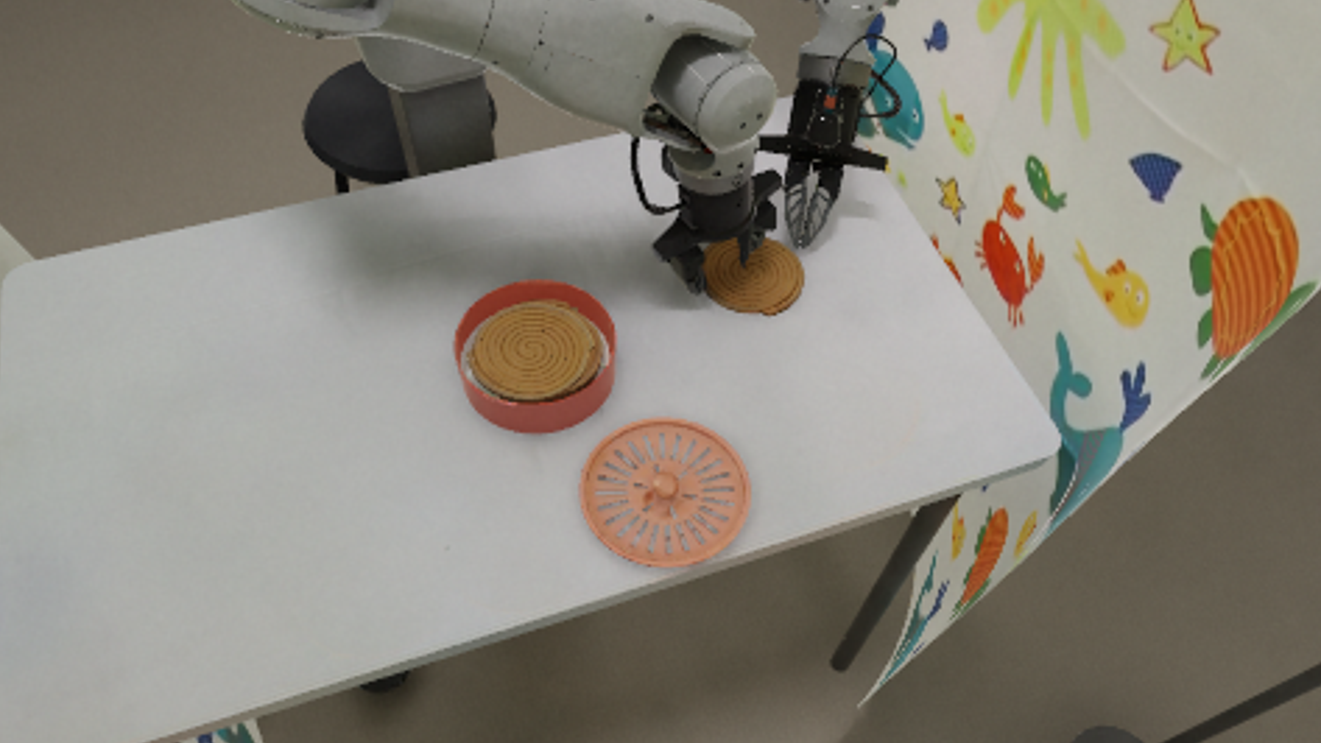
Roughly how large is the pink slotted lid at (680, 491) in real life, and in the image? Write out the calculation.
Actual size: about 16.3 cm
Opposite edges: (578, 491), (751, 491)
Size in pixels = 751 - 578 = 173 px
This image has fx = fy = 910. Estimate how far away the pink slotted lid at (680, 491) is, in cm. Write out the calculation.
Distance = focal length * actual size / size in pixels = 910 * 16.3 / 173 = 85.7 cm
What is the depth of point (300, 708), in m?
1.47
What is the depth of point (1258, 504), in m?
1.78
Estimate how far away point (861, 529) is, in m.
1.70
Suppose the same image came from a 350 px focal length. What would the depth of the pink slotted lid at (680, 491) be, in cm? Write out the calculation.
Distance = focal length * actual size / size in pixels = 350 * 16.3 / 173 = 33.0 cm
